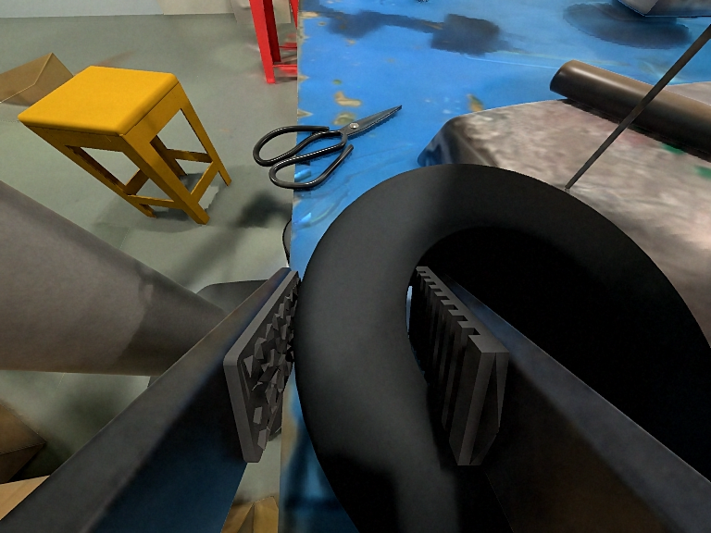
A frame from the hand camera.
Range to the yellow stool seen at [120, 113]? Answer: Around 67.3 cm
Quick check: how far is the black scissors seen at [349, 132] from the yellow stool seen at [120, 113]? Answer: Around 85.9 cm
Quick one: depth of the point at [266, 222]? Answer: Around 107.1 cm
